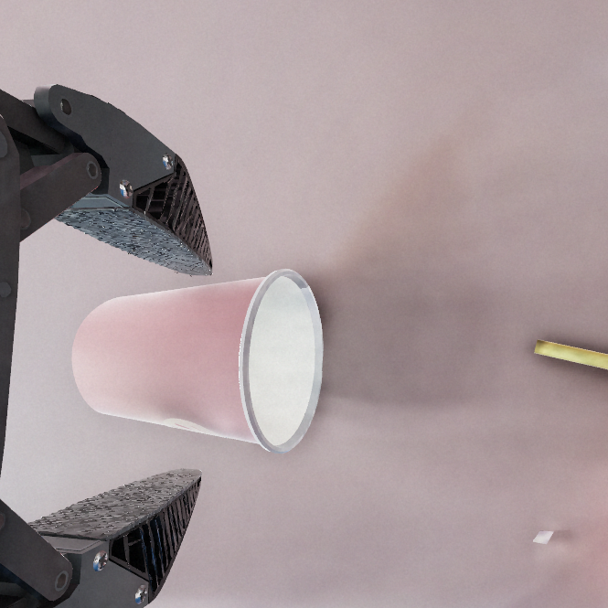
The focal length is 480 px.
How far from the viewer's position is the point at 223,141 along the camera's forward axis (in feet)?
0.855

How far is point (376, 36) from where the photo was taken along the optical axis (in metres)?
0.242

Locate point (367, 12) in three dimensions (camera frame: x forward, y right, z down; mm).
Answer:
(246, 32, -143)

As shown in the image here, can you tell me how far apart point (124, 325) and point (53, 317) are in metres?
0.106

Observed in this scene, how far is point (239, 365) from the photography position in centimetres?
16.2

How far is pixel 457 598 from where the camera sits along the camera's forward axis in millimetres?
193

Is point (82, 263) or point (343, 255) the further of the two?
point (82, 263)

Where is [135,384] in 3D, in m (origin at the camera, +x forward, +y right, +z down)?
(0.190, -0.064, 0.032)

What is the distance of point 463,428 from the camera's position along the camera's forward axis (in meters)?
0.202

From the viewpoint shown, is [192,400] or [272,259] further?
[272,259]

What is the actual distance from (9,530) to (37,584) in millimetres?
15

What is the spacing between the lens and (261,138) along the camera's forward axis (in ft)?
0.833

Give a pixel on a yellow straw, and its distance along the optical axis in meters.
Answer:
(582, 355), 0.184 meters

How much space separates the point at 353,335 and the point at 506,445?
83 millimetres

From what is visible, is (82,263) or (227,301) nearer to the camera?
(227,301)

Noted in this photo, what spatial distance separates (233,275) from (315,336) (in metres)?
0.055

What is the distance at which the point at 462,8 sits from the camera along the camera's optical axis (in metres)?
0.230

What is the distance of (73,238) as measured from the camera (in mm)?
282
